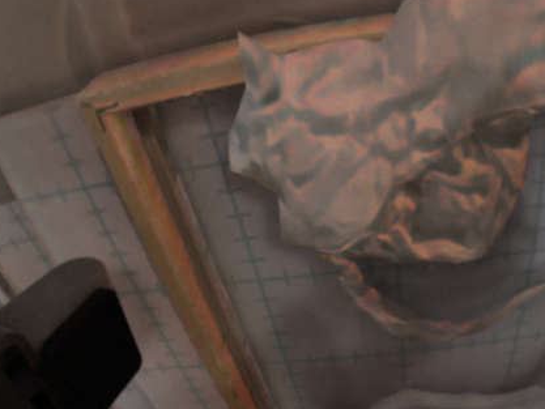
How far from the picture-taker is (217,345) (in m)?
0.18

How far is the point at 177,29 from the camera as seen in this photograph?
0.13 m

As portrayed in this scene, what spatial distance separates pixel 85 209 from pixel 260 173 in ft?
0.24

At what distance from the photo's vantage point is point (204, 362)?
0.592 feet

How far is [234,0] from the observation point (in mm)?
124

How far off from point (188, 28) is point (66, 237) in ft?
0.30

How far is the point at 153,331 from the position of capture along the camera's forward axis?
0.20m

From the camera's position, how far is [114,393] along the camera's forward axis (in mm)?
93

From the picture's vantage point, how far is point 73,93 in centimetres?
14.3

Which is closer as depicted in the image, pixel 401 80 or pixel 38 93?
pixel 401 80

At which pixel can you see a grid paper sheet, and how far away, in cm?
(11,224), 17.5 cm

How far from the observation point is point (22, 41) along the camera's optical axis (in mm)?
134

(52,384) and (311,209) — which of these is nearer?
(52,384)

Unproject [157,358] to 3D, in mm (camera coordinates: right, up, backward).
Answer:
(-53, -69, -214)

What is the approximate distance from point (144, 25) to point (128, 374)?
0.300 feet

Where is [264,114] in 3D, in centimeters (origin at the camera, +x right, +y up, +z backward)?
(-0.2, 2.2, -11.9)

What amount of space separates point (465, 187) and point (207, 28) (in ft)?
0.27

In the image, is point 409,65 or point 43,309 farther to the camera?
point 409,65

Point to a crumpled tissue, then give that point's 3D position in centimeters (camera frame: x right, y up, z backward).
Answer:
(450, 150), at (4.5, 1.4, -12.1)
